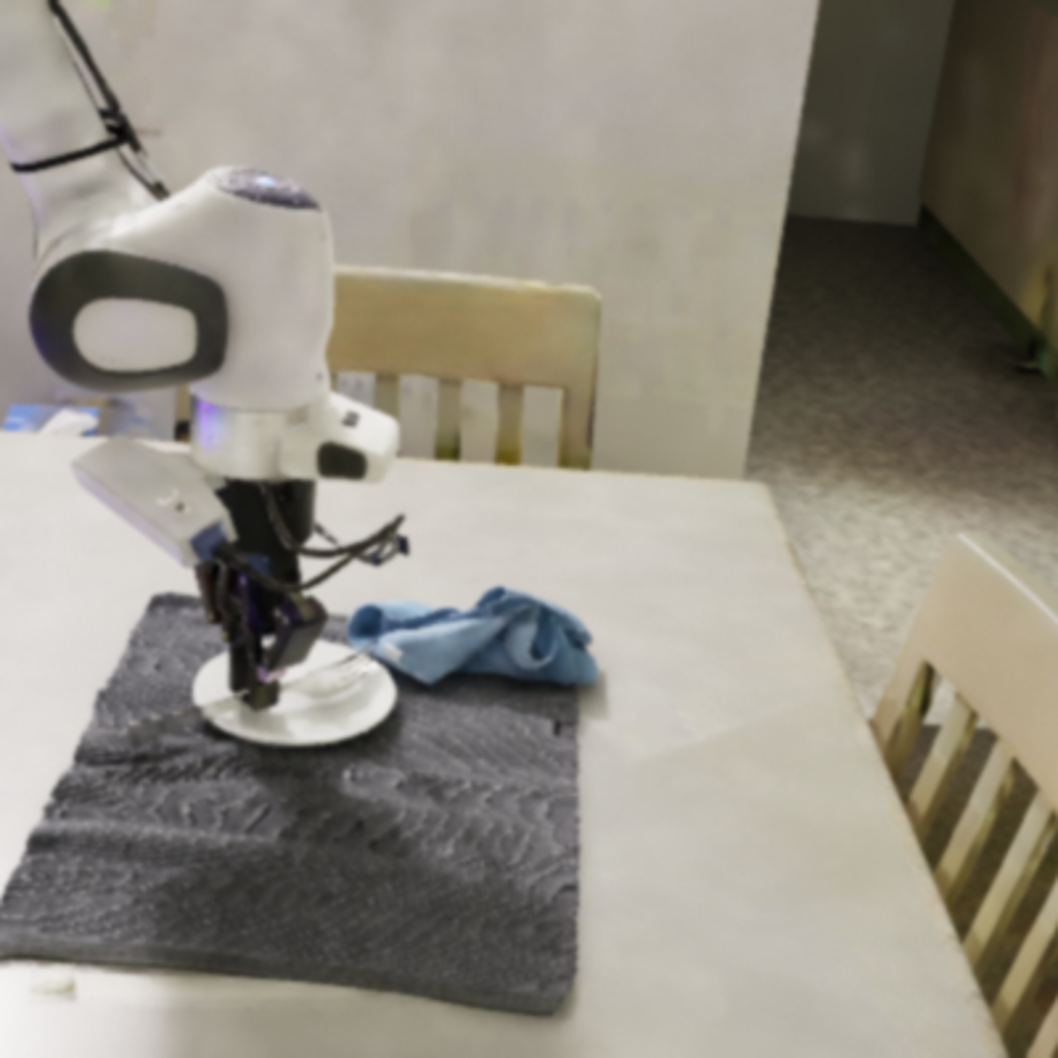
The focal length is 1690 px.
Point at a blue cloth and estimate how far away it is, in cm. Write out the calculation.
Location: (522, 646)
Edge pixels: (346, 636), (592, 636)
Size in the image = 592 - 346 = 246 px
Actual size ≈ 18.3 cm
Distance from the camera = focal length · actual size / size in the image = 1690 · 18.3 / 246 = 125.7 cm
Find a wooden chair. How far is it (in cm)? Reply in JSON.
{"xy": [493, 313], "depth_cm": 166.9}
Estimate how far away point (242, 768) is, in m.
1.101
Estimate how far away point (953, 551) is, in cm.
125.3
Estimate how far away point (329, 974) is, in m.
0.931
